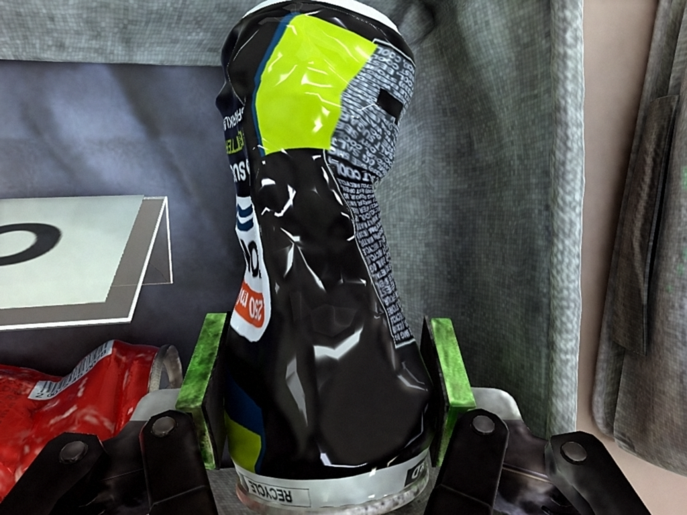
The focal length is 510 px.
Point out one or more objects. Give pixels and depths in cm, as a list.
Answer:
- crushed can (302,194): 13.4 cm
- white can sign (68,283): 13.5 cm

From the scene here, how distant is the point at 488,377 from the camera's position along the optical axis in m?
0.185

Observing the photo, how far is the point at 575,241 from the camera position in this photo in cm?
13.8

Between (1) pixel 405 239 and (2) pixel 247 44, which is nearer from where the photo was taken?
(2) pixel 247 44

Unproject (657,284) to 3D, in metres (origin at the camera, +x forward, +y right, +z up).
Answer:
(0.205, 0.127, -0.011)

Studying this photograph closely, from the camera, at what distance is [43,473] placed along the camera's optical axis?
0.351ft

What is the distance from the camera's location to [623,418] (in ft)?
0.773

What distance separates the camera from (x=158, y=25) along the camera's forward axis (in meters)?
0.181

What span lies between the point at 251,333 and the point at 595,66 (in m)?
0.195

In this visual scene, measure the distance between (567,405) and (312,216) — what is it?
0.088 m

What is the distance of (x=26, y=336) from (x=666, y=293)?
0.244 meters

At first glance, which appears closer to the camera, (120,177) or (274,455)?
(274,455)

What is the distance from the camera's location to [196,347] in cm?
14.2

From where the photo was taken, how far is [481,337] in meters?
0.188

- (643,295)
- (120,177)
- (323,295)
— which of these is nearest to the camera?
(323,295)

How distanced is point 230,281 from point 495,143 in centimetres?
11.2

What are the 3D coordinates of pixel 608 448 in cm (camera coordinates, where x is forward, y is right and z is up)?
(25.7, 13.4, -9.7)

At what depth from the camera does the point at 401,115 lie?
14.4cm
